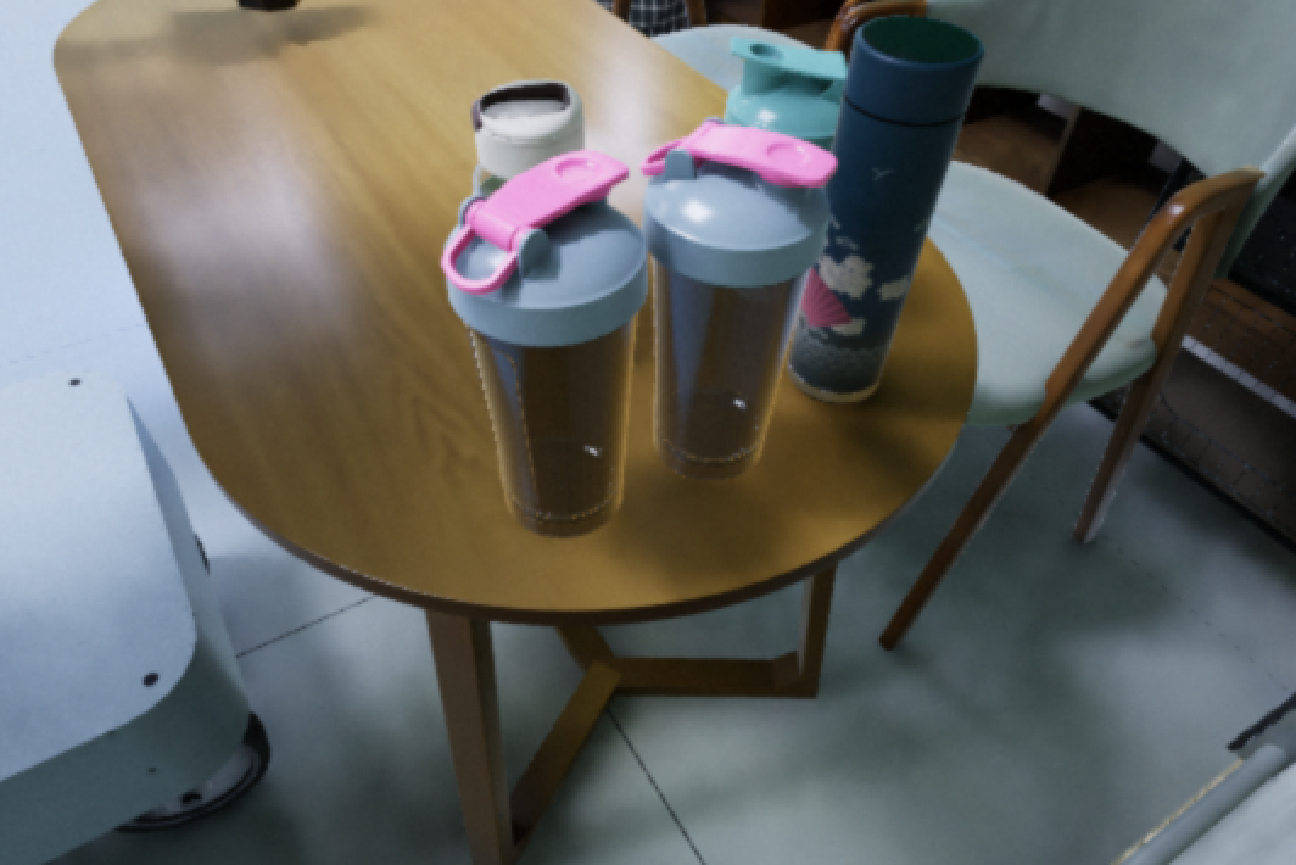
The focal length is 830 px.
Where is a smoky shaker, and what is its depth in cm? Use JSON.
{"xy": [581, 439], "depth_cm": 42.4}
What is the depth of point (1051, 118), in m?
2.017
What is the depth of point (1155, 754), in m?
1.052
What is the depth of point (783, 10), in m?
2.301
